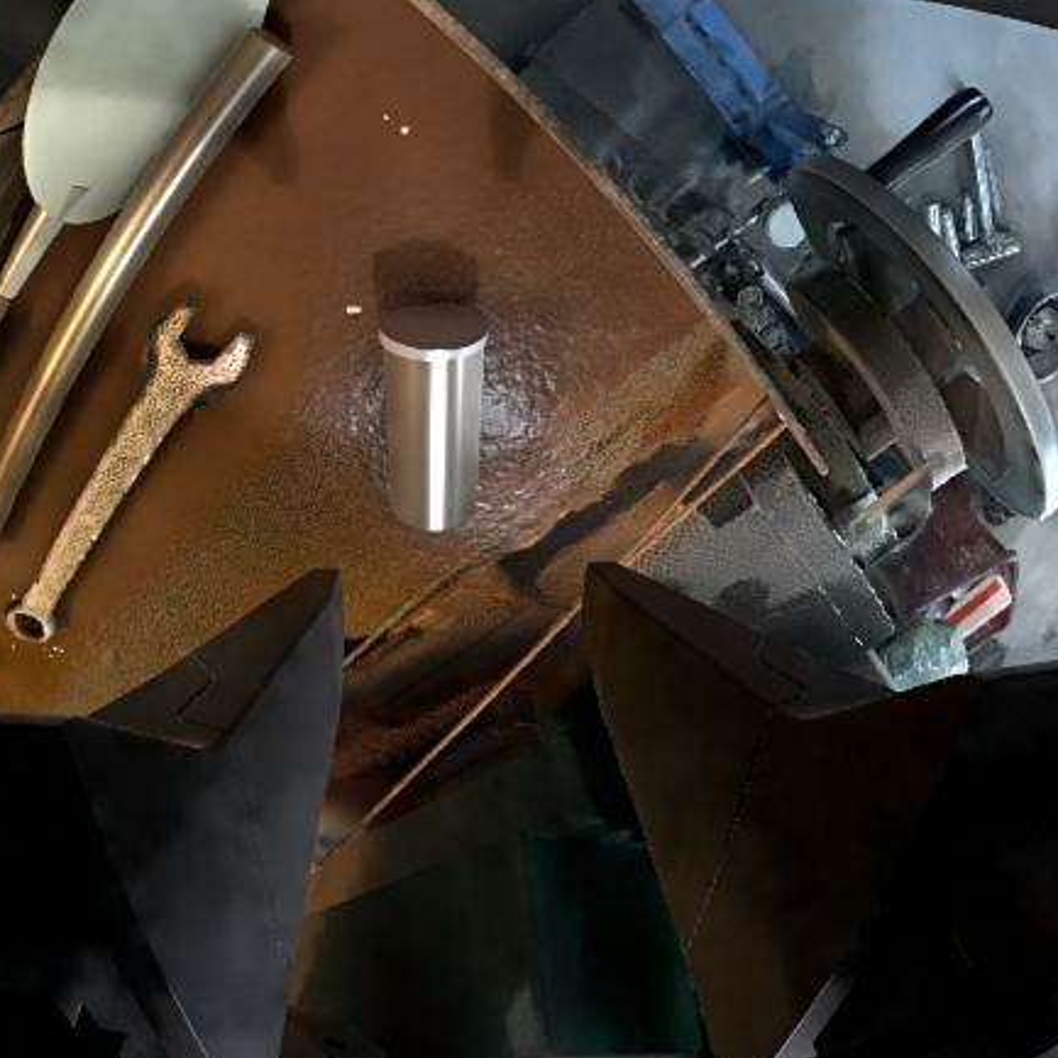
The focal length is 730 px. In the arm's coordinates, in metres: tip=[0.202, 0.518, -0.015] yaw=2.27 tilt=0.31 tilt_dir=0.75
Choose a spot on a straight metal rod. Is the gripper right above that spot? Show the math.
Straight metal rod: at (213, 123)
Spot straight below the gripper: (443, 427)
Offset right in the image ≈ -0.039 m
Offset up in the image ≈ 0.060 m
Image right, in the arm's axes = (cos(yaw), sin(yaw)) = (cos(2.27), sin(2.27)) = (-0.644, 0.765)
Image up, in the arm's axes = (-sin(yaw), cos(yaw)) = (-0.765, -0.644)
Move = offset right × image right + offset up × image up = -0.039 × (-0.644, 0.765) + 0.060 × (-0.765, -0.644) = (-0.021, -0.068) m
Goal = tip + move = (0.202, 0.518) + (-0.021, -0.068) = (0.181, 0.450) m
Distance to move = √((-0.021)² + (-0.068)²) = 0.071 m
Lined up (within 0.02 m)? 0.071 ≥ 0.02, so no
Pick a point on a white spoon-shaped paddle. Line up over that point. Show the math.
White spoon-shaped paddle: at (206, 1)
Spot straight below the gripper: (443, 427)
Offset right in the image ≈ -0.038 m
Offset up in the image ≈ 0.083 m
Image right, in the arm's axes = (cos(yaw), sin(yaw)) = (cos(2.27), sin(2.27)) = (-0.644, 0.765)
Image up, in the arm's axes = (-sin(yaw), cos(yaw)) = (-0.765, -0.644)
Move = offset right × image right + offset up × image up = -0.038 × (-0.644, 0.765) + 0.083 × (-0.765, -0.644) = (-0.039, -0.083) m
Goal = tip + move = (0.202, 0.518) + (-0.039, -0.083) = (0.163, 0.435) m
Distance to move = √((-0.039)² + (-0.083)²) = 0.092 m
Lined up to begin with (within 0.02 m)? 0.092 ≥ 0.02, so no
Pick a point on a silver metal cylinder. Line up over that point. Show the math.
Silver metal cylinder: at (438, 353)
Spot straight below the gripper: (443, 427)
Offset right in the image ≈ -0.001 m
Offset up in the image ≈ 0.017 m
Image right, in the arm's axes = (cos(yaw), sin(yaw)) = (cos(2.27), sin(2.27)) = (-0.644, 0.765)
Image up, in the arm's axes = (-sin(yaw), cos(yaw)) = (-0.765, -0.644)
Move = offset right × image right + offset up × image up = -0.001 × (-0.644, 0.765) + 0.017 × (-0.765, -0.644) = (-0.012, -0.012) m
Goal = tip + move = (0.202, 0.518) + (-0.012, -0.012) = (0.190, 0.506) m
Distance to move = √((-0.012)² + (-0.012)²) = 0.017 m
Lined up to begin with (within 0.02 m)? 0.017 < 0.02, so yes
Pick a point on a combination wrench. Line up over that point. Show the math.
Combination wrench: at (147, 423)
Spot straight below the gripper: (443, 427)
Offset right in the image ≈ -0.066 m
Offset up in the image ≈ -0.005 m
Image right, in the arm's axes = (cos(yaw), sin(yaw)) = (cos(2.27), sin(2.27)) = (-0.644, 0.765)
Image up, in the arm's axes = (-sin(yaw), cos(yaw)) = (-0.765, -0.644)
Move = offset right × image right + offset up × image up = -0.066 × (-0.644, 0.765) + (-0.005) × (-0.765, -0.644) = (0.046, -0.047) m
Goal = tip + move = (0.202, 0.518) + (0.046, -0.047) = (0.248, 0.471) m
Distance to move = √(0.046² + (-0.047)²) = 0.066 m
Lined up to begin with (within 0.02 m)? 0.066 ≥ 0.02, so no
